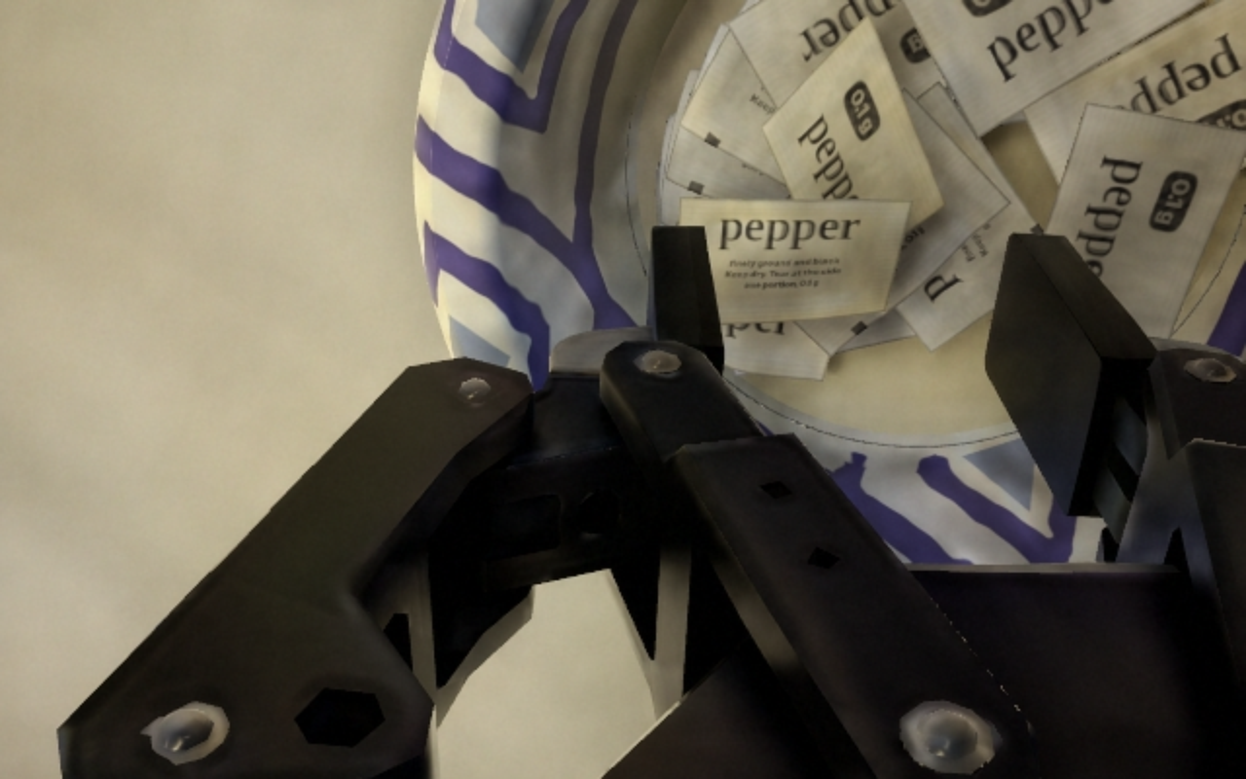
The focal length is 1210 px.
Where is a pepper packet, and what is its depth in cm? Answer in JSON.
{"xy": [785, 259], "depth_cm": 19.0}
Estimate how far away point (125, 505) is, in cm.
23.0
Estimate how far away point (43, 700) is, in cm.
25.0
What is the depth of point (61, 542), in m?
0.234
